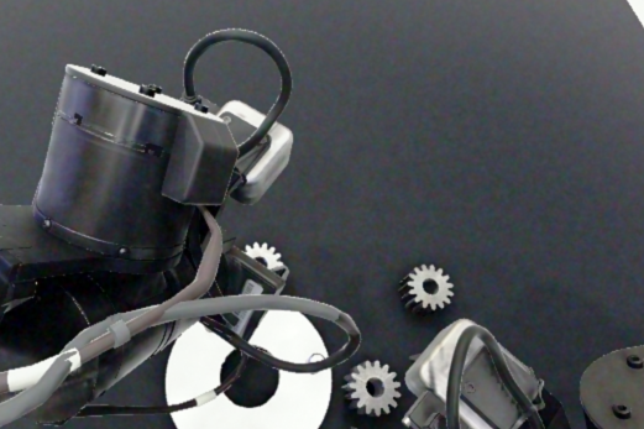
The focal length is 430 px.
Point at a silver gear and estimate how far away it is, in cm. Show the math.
Location: (364, 402)
Edges: (371, 362), (371, 416)
Span in the image = 416 - 362 = 54 px
Physical span ≈ 4.2 cm
Depth = focal length · physical span / span in the image = 430 · 4.2 / 54 = 33.4 cm
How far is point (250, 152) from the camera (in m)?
0.209
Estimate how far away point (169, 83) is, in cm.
48.3
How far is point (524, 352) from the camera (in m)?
0.393
